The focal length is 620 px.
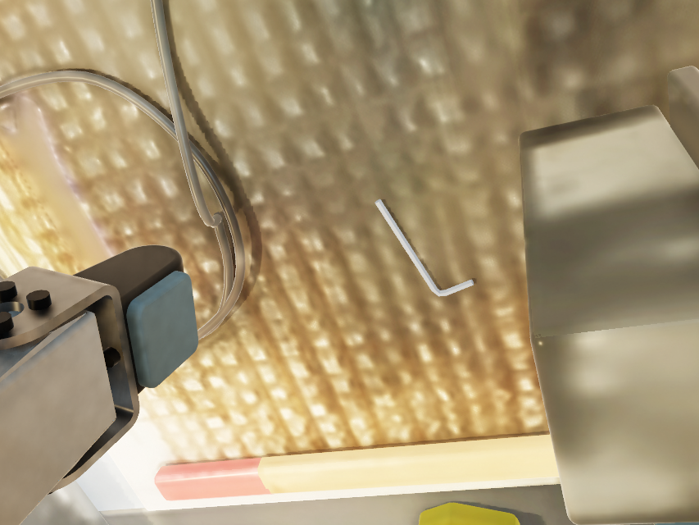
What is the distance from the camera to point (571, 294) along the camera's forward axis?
0.129 m

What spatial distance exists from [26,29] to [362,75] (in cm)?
14.6

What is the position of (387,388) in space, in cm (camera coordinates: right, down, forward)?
(2.0, 6.8, 33.7)

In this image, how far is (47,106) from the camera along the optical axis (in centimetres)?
28.8

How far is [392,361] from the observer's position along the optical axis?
12.83 inches

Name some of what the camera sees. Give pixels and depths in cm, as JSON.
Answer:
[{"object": "long thin cable", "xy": [169, 76], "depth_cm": 26.2}, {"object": "small silver hex key", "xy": [453, 289], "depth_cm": 29.1}, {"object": "hammer", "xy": [356, 475], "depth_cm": 35.8}]

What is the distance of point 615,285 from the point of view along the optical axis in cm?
12.7

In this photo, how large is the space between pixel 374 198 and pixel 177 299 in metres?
0.154

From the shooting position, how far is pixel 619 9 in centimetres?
21.9

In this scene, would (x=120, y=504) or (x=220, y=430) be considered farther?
(x=120, y=504)

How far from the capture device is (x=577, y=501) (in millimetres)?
142

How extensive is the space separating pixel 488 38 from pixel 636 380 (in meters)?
0.155

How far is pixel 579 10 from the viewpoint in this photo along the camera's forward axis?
0.221 m

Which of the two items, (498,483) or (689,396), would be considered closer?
(689,396)

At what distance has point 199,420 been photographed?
38.1cm

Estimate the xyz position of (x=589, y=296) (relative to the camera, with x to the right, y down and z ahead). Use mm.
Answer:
(49, 7, 126)

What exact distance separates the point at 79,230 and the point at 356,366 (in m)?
0.159

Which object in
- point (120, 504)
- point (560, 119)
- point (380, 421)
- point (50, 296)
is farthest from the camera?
point (120, 504)
